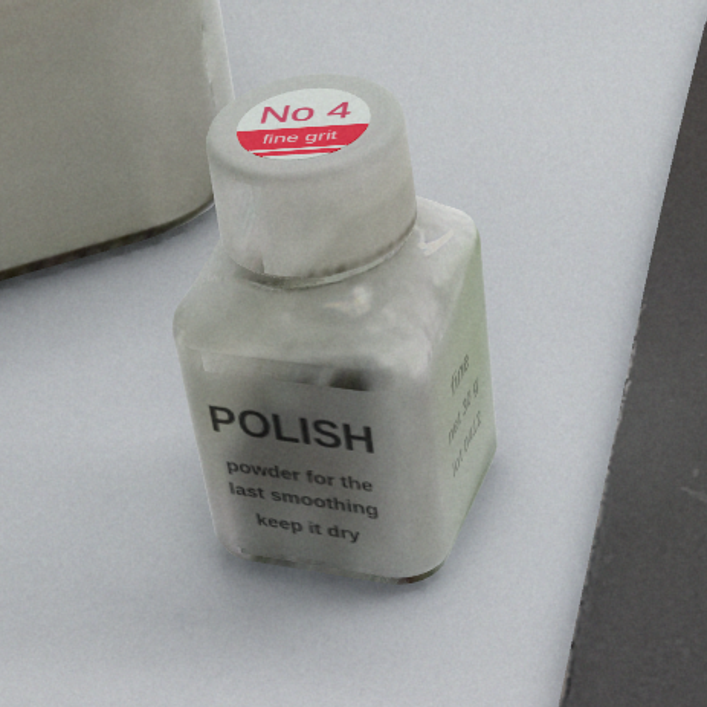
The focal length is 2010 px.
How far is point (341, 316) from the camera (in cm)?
29.8
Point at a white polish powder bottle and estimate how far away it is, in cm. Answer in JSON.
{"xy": [393, 475], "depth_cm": 31.0}
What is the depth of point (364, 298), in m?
0.298
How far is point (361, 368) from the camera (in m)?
0.297
